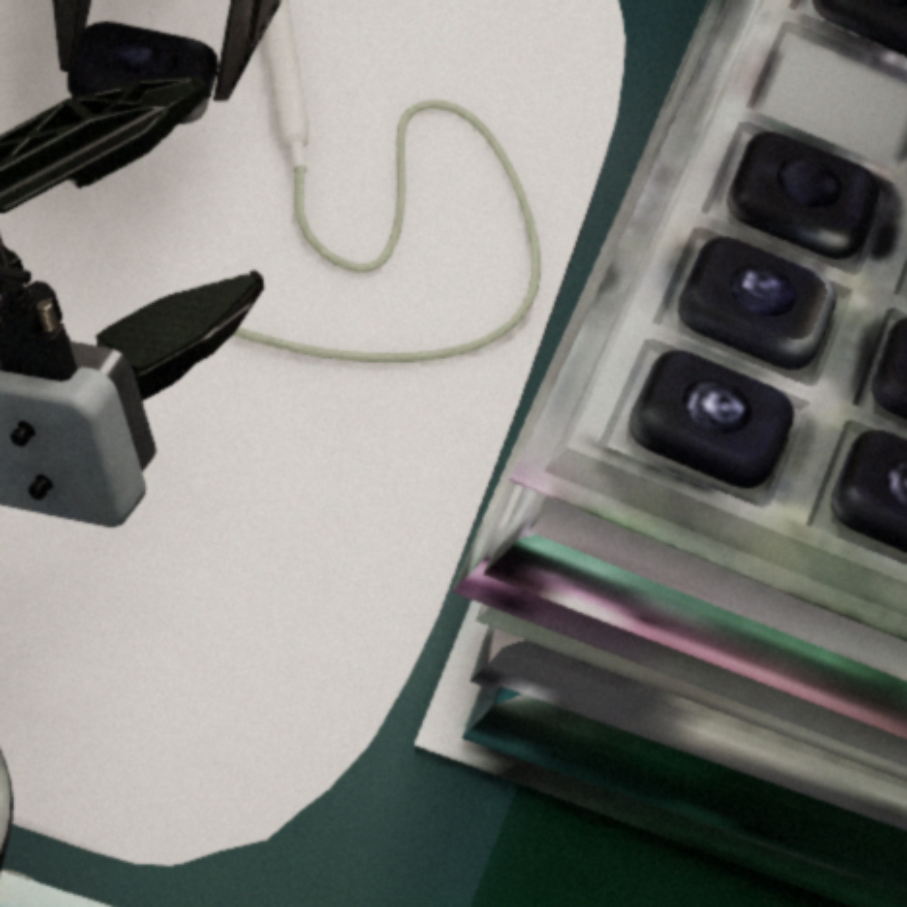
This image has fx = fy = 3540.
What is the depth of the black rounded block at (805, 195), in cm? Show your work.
Actual size ≈ 4.9 cm
Edges: (736, 168), (869, 221)
Size in pixels = √((869 - 736)² + (221 - 168)²) = 143 px
Distance from the camera = focal length × actual size / size in pixels = 3540 × 4.9 / 143 = 121.3 cm
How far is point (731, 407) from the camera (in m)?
1.140
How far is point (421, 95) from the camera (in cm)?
136.4
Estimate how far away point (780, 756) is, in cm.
116.6
